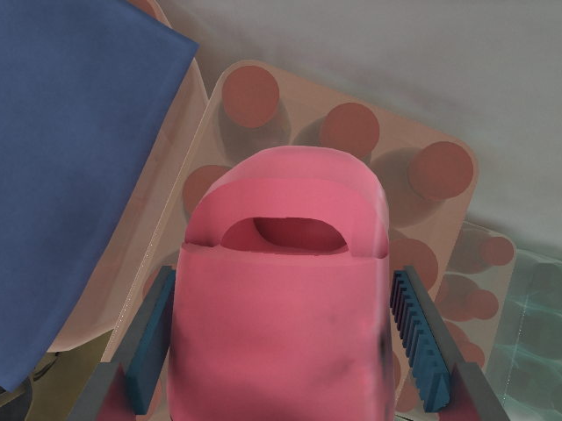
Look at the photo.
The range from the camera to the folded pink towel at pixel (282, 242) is 192 mm.
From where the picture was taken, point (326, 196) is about 135 mm away.
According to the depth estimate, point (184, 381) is 126 mm from the camera.
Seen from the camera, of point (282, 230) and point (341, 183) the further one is point (282, 230).
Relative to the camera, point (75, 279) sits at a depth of 218 mm.
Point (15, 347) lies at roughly 212 mm from the camera.
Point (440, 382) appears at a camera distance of 110 mm.
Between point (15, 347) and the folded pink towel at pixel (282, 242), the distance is 148 mm.
